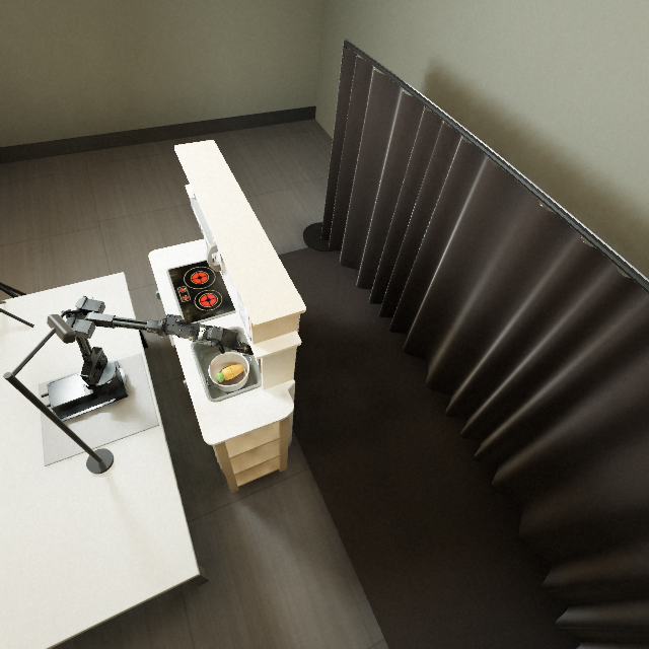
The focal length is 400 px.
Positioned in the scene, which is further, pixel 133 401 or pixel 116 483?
pixel 133 401

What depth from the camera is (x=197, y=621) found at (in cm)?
130.3

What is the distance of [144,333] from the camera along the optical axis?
193.8 centimetres

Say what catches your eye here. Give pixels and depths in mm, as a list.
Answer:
- metal pot [214,365]: 1270 mm

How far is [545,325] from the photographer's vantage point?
1240mm

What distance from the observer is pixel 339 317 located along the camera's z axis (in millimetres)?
2092

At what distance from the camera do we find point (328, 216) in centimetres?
228.5

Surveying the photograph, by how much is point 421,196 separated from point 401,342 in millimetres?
766

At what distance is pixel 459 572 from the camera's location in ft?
4.748

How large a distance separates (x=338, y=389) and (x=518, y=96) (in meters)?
1.425

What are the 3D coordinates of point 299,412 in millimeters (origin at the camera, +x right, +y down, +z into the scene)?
(-108, 382, 1760)

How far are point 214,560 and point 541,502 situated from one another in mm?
1185

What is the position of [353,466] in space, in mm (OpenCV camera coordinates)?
(117, 578, 1638)

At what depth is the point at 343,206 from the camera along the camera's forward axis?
213.3cm

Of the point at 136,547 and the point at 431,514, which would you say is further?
the point at 431,514

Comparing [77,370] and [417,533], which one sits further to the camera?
[417,533]

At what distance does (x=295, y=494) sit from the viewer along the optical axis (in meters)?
1.562

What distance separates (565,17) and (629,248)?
2.692 feet
